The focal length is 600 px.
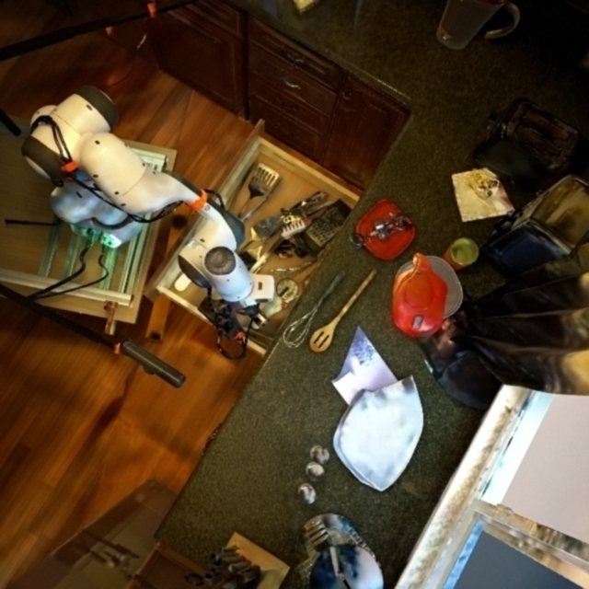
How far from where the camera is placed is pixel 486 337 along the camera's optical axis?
167.3cm

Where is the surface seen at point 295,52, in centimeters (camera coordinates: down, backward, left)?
(-82.7, -204.0, -0.5)

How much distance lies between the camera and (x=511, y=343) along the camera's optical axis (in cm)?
154.9

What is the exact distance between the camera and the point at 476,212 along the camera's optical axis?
1840 millimetres

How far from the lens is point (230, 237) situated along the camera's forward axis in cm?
140.1

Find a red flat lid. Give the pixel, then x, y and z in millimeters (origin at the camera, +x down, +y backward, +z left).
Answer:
(375,244), at (-150, -1786, -244)

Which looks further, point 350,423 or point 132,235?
point 132,235

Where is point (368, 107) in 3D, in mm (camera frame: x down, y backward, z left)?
(-649, -2065, -257)

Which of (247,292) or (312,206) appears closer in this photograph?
(247,292)

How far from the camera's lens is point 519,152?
1.71 meters

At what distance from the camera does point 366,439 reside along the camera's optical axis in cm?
167.7

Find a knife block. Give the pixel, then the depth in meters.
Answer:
(244, 567), 1.362 meters

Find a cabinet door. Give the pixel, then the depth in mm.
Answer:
(213,67), 2425 mm

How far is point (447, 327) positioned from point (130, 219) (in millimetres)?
994

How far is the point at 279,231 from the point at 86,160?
0.85m

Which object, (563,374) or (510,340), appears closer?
(563,374)

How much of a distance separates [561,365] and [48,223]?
151.2 centimetres

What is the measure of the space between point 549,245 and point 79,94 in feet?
3.77

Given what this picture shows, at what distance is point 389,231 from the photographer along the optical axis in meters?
1.78

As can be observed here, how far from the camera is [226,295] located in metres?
1.40

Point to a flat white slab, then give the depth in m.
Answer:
(391, 428), 1.682 m
